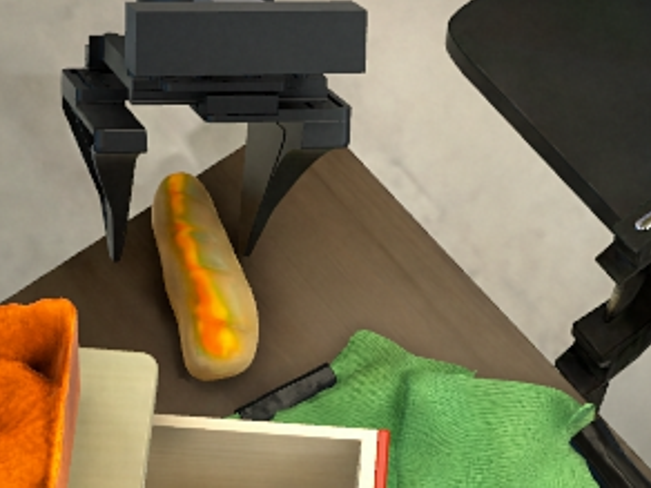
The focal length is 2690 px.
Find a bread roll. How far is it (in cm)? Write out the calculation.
Pixel: (203, 277)
Edge pixels: (165, 284), (240, 265)
Span in the image = √((240 - 165)² + (284 - 265)²) = 77 px
True span ≈ 3.4 cm
Distance from the camera = focal length × true span / span in the image = 2690 × 3.4 / 77 = 118.8 cm
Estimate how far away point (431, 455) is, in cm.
116.8
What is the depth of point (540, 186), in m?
2.102
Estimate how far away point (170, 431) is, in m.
1.062
